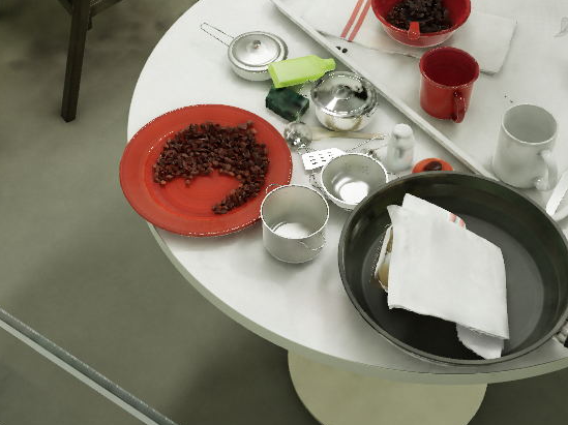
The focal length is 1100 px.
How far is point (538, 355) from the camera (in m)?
1.423
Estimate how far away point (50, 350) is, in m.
1.637
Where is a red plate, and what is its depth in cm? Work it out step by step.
Position in the image: (143, 151)
Edge pixels: (119, 170), (292, 170)
Size in the image = 292 - 119 = 173 px
Actual size: about 26.1 cm
Depth = focal length * actual size / size in the image = 1100 * 26.1 / 173 = 166.0 cm
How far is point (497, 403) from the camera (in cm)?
215.6
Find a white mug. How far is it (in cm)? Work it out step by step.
Position in the image: (530, 157)
Edge pixels: (521, 188), (537, 105)
Size in the image = sqrt((537 - 521)^2 + (188 - 105)^2) = 85 px
Actual size: about 12.3 cm
Depth = focal length * actual size / size in the image = 1100 * 12.3 / 85 = 159.2 cm
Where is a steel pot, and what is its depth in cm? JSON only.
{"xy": [341, 122], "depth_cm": 170.0}
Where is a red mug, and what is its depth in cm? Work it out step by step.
Position in the image: (448, 79)
Edge pixels: (434, 117), (455, 47)
Size in the image = sqrt((455 - 434)^2 + (117 - 47)^2) = 73 px
Actual size: about 11.5 cm
Depth = focal length * actual size / size in the image = 1100 * 11.5 / 73 = 173.3 cm
